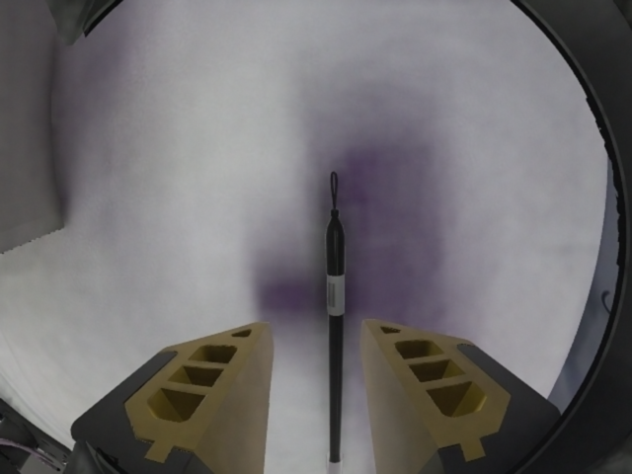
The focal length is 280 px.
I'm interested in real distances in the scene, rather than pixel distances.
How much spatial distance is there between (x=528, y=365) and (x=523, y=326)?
0.06 meters

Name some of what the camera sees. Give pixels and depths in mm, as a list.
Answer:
- black calligraphy brush (335, 397): 151 mm

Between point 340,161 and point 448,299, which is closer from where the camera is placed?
point 340,161

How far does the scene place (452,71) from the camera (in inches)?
4.56

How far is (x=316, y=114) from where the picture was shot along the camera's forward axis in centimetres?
11.9

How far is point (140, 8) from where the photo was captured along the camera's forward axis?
9.3cm

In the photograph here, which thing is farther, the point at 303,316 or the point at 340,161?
the point at 303,316

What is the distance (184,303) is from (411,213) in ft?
0.42

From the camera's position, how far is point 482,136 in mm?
126

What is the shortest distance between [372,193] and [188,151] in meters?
0.09

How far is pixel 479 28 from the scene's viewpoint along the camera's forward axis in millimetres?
108

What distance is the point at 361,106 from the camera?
4.69 inches

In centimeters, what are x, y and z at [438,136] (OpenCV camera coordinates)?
(6.1, -5.0, 12.5)

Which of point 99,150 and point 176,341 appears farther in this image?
point 176,341

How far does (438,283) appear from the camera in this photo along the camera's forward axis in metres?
0.15

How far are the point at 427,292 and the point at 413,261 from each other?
0.074 ft

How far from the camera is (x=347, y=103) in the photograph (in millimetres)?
118

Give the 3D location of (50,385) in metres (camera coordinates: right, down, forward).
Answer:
(-0.251, 0.141, 0.156)
